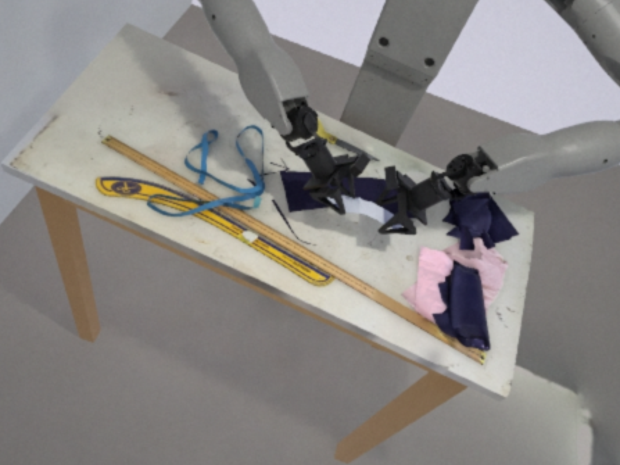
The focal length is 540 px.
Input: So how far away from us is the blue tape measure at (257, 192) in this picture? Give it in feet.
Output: 4.3
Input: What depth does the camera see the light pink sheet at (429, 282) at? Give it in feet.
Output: 4.2
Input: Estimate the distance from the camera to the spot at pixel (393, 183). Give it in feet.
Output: 3.6
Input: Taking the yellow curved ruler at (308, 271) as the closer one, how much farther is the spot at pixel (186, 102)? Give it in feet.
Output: 0.6
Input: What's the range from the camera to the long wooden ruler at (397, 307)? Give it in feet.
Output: 4.0
